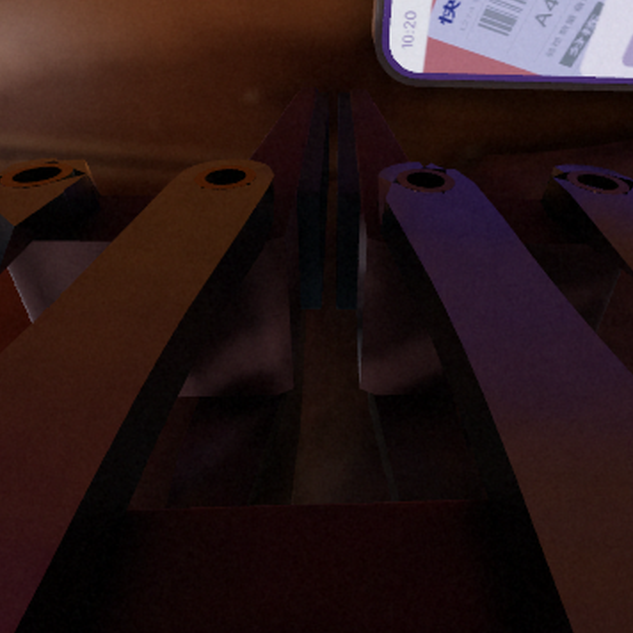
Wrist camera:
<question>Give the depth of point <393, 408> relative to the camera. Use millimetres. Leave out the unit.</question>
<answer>54</answer>
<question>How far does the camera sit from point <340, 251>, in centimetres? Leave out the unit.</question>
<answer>5.6</answer>
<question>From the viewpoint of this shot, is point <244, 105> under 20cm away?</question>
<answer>Yes.</answer>
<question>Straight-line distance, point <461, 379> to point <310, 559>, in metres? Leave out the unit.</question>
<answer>0.011</answer>
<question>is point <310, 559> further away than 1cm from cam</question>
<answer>Yes.</answer>
